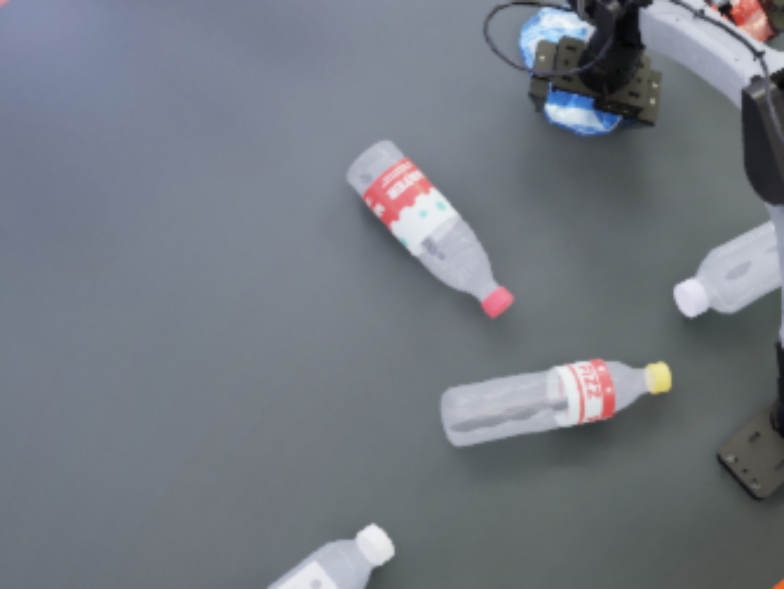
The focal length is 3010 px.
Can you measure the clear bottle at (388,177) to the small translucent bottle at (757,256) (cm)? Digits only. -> 40
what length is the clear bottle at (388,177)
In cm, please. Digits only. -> 22
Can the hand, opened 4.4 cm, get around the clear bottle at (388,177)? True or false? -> false
